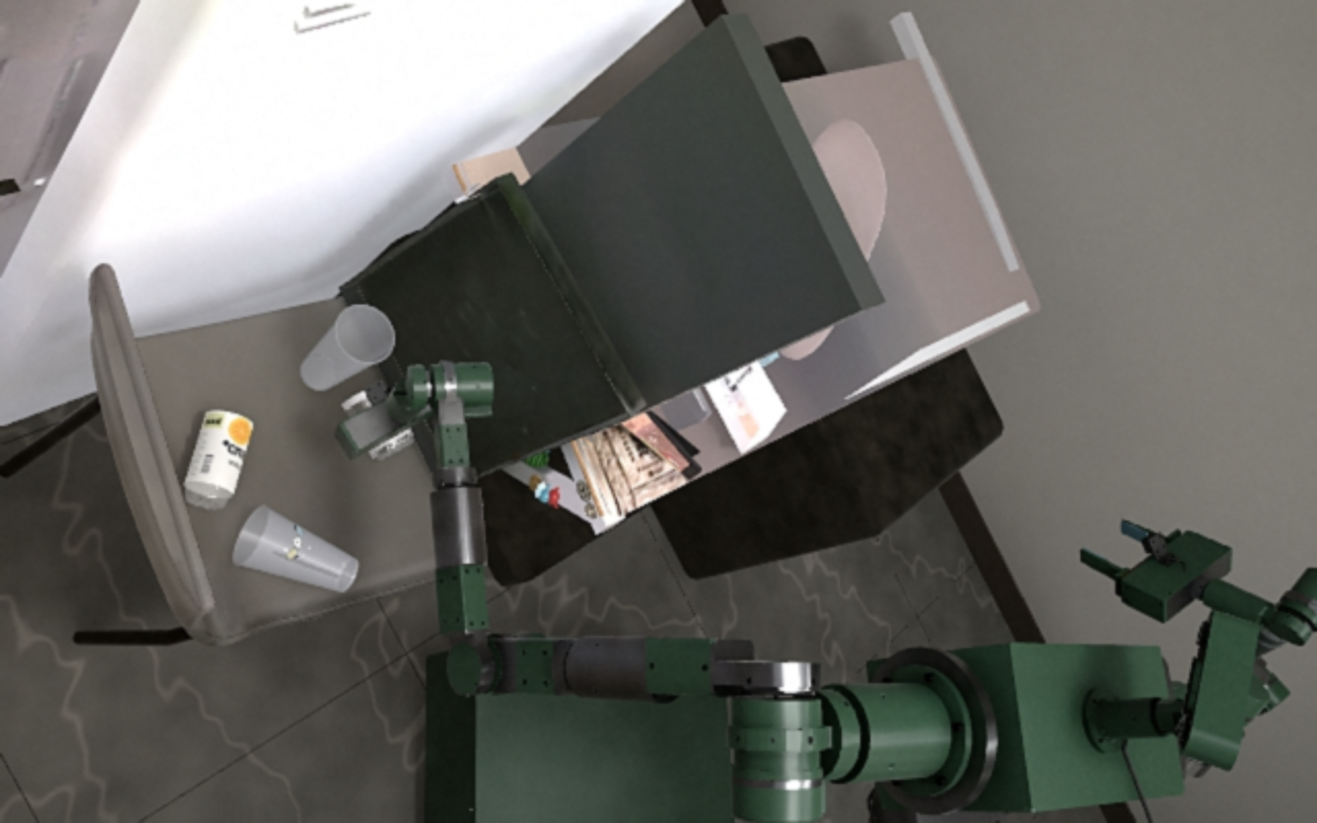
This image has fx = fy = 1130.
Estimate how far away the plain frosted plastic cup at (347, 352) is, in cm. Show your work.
Real size ≈ 6.6 cm
Edges: (327, 332), (363, 368)
Apparent size = √((363 - 327)² + (368 - 332)²) = 51 px
Distance from the camera = focal length · real size / apparent size = 1130 · 6.6 / 51 = 146.2 cm
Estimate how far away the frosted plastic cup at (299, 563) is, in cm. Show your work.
Real size ≈ 15.7 cm
Edges: (240, 529), (345, 590)
Apparent size = √((345 - 240)² + (590 - 529)²) = 121 px
Distance from the camera = focal length · real size / apparent size = 1130 · 15.7 / 121 = 146.6 cm
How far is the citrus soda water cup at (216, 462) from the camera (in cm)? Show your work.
Real size ≈ 12.8 cm
Edges: (202, 508), (232, 412)
Apparent size = √((232 - 202)² + (508 - 412)²) = 101 px
Distance from the camera = focal length · real size / apparent size = 1130 · 12.8 / 101 = 143.2 cm
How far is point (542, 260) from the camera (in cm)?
137.6
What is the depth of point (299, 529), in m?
1.467
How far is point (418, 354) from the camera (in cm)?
162.6
